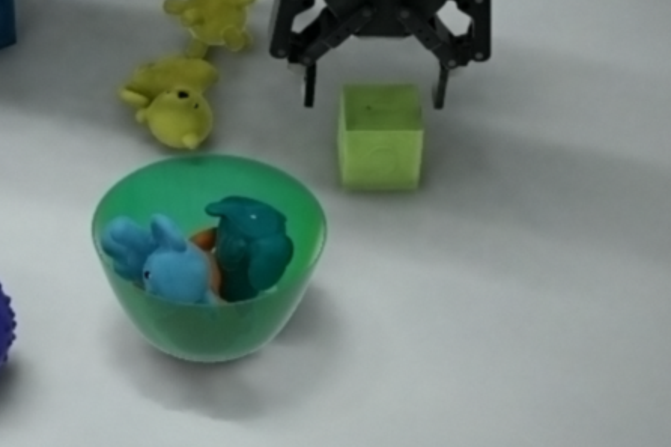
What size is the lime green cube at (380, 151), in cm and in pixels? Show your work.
Actual size ≈ 7.4 cm
Edge pixels: (380, 84), (380, 189)
Size in the image = 189 - 84 = 105 px
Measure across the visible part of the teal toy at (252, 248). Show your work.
Actual size ≈ 6.6 cm
Edge pixels: (244, 197), (259, 293)
Size in the image = sqrt((259 - 244)^2 + (293 - 197)^2) = 97 px
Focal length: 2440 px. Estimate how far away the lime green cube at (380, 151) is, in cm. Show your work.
Depth = focal length * actual size / size in the image = 2440 * 7.4 / 105 = 172.0 cm
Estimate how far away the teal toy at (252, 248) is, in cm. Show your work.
Depth = focal length * actual size / size in the image = 2440 * 6.6 / 97 = 166.0 cm
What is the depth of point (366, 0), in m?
1.639
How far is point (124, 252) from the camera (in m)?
1.550
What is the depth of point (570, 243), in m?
1.689
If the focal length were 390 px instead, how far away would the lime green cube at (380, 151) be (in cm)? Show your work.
Depth = focal length * actual size / size in the image = 390 * 7.4 / 105 = 27.5 cm
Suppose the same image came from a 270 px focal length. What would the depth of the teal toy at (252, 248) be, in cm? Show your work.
Depth = focal length * actual size / size in the image = 270 * 6.6 / 97 = 18.4 cm
